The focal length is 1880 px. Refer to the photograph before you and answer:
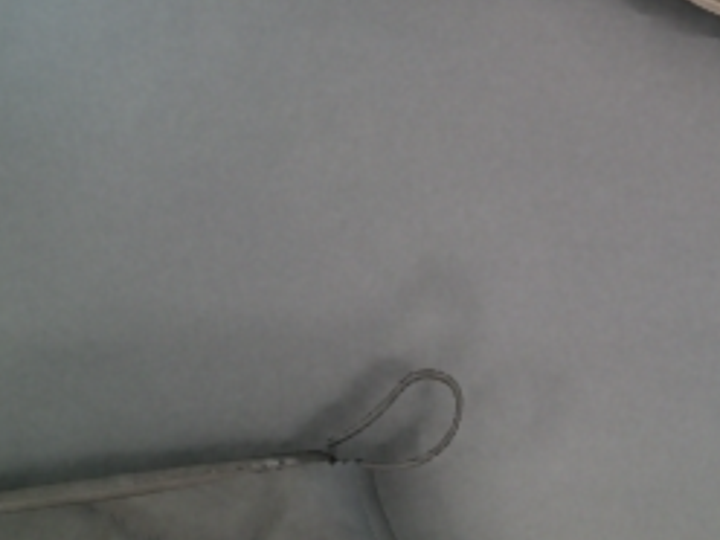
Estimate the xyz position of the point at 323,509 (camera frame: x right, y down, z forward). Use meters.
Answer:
(-0.009, 0.063, 0.500)

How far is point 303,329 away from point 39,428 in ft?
0.261

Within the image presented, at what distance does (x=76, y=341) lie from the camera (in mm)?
545

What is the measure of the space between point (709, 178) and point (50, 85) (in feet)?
0.643

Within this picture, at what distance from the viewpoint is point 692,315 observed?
54.0 cm

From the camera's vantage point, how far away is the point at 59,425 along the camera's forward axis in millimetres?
541

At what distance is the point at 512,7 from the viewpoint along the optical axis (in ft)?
1.833

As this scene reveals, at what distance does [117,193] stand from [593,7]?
0.151 metres

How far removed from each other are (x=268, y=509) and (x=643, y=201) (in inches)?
5.60

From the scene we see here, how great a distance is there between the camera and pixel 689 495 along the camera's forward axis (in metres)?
0.531

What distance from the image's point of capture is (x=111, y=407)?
1.775 ft

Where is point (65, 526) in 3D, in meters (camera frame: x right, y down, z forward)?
(-0.077, 0.067, 0.501)

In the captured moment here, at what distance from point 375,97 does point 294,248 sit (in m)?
0.051

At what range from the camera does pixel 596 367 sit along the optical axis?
538mm

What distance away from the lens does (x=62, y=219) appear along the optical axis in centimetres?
55.1

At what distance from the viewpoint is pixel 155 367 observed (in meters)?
0.543

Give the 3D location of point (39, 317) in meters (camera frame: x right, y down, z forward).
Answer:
(-0.092, 0.014, 0.546)
